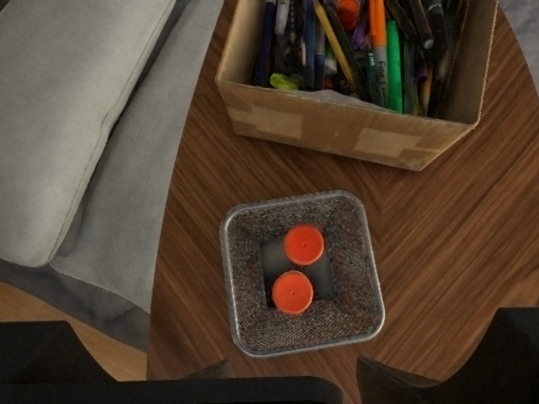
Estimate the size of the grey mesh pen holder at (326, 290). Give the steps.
True size ~ 10.0 cm
Edges: (287, 197), (313, 350)
Apparent size = sqrt((313 - 287)**2 + (350 - 197)**2) = 155 px
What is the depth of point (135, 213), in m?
0.649
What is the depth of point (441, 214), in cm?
34.1
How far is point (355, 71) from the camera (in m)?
0.320
